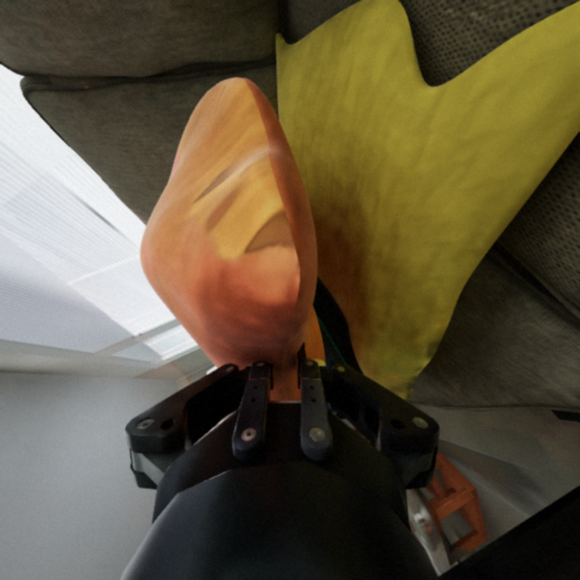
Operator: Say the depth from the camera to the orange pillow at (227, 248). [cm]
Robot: 7.0 centimetres
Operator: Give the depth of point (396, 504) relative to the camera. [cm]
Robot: 6.0 centimetres
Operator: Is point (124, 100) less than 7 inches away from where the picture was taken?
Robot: Nope
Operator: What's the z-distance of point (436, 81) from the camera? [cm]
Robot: 15.0 centimetres
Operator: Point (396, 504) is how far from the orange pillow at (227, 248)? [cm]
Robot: 9.4 centimetres
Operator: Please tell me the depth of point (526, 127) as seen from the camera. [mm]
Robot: 97 millimetres
